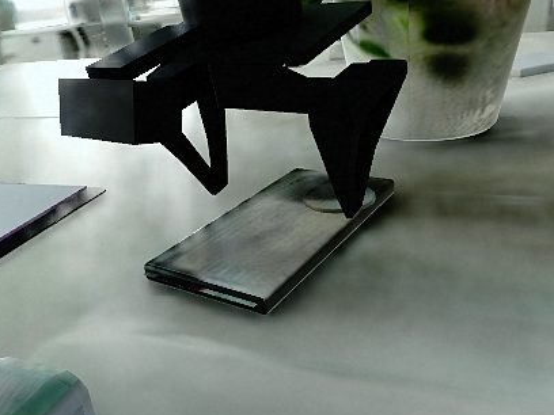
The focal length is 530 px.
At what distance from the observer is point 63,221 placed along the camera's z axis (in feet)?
1.195

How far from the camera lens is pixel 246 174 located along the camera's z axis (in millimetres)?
424

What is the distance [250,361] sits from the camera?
0.212m

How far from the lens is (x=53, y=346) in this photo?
0.231m

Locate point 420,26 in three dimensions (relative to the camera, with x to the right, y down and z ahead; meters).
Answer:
(0.108, -0.137, 0.410)

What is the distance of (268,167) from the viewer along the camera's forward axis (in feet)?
1.426

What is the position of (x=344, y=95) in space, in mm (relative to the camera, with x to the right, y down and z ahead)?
(27, -45, 215)

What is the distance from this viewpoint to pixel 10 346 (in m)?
0.234

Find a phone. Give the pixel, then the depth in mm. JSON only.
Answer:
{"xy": [277, 247], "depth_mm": 278}

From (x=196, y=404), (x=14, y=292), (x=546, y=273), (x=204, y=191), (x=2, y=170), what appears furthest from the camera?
(x=2, y=170)

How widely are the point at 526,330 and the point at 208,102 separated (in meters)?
0.209

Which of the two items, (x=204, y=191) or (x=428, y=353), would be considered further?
(x=204, y=191)

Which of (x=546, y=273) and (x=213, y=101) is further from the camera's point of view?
(x=213, y=101)

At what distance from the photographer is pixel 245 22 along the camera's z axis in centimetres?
23.1

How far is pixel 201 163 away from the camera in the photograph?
1.038 ft

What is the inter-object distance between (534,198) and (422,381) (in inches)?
7.41

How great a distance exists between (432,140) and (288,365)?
0.307m

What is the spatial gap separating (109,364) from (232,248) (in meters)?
0.090
